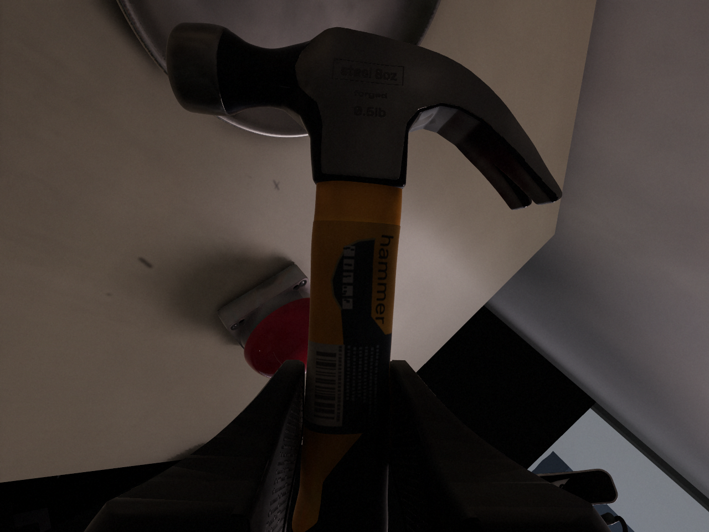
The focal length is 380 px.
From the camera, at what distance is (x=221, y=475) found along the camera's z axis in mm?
64

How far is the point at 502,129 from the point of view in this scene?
99 millimetres

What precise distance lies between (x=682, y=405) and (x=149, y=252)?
152.3 cm

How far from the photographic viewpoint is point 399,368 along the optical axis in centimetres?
11.1

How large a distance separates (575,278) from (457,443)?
111.5 cm

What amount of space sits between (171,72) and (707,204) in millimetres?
646

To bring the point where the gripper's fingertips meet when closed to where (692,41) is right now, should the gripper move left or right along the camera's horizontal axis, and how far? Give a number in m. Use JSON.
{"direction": "right", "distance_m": 0.324}

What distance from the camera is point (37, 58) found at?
163mm

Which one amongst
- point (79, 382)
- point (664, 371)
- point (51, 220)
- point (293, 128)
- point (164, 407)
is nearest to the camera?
point (51, 220)

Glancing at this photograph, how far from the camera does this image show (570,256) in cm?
94.3

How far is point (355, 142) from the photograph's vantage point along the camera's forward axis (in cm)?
10.1

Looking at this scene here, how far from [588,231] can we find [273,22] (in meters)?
0.781

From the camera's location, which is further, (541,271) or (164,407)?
(541,271)

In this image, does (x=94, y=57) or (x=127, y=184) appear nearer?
(x=94, y=57)

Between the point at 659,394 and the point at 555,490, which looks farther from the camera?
the point at 659,394

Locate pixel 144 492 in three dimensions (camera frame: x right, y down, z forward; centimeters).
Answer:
(-3.2, 3.5, 5.8)

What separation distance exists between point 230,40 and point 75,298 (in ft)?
0.730

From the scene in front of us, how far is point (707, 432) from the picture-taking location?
1181 millimetres

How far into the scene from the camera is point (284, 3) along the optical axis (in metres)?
0.209

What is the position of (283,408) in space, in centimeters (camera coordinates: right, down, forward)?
(-1.7, 3.4, 8.9)

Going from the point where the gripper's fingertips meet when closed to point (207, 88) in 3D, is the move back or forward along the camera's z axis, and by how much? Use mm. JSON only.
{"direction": "back", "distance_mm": 23}

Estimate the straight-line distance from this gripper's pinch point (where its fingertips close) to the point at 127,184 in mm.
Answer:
183

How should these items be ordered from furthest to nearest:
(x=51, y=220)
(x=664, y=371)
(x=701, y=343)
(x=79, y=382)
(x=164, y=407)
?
(x=664, y=371) → (x=701, y=343) → (x=164, y=407) → (x=79, y=382) → (x=51, y=220)

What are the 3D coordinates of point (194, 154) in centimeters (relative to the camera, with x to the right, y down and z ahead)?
(-9.9, -6.9, 23.3)

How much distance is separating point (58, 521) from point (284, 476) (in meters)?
0.561

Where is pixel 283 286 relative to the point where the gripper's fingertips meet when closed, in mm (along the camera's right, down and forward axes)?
(-61, -19, 221)

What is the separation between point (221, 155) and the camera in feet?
0.802
